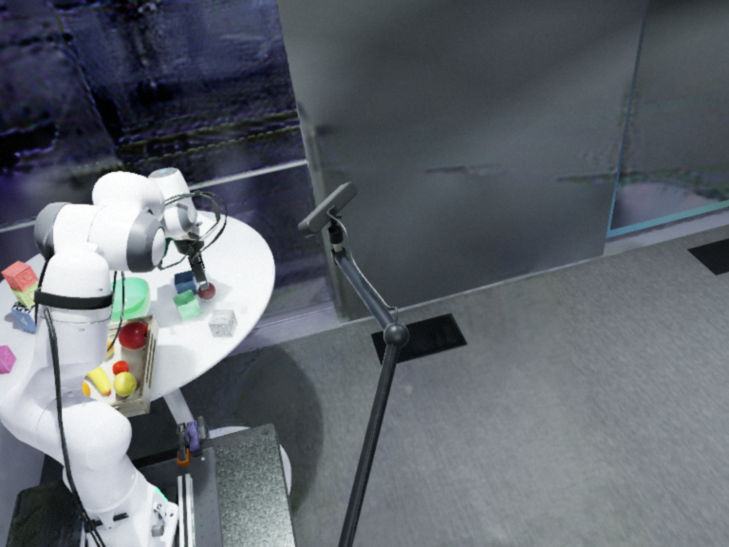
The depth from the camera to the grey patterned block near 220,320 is 1.58 meters.
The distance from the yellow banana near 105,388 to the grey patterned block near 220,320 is 0.32 meters.
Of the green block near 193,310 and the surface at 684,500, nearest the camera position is the green block near 193,310.
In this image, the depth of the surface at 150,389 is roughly 1.48 meters.
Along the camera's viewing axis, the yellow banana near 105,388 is 1.48 meters out.
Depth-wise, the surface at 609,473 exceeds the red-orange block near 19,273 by 0.72 meters.
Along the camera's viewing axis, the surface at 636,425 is 2.49 meters out.
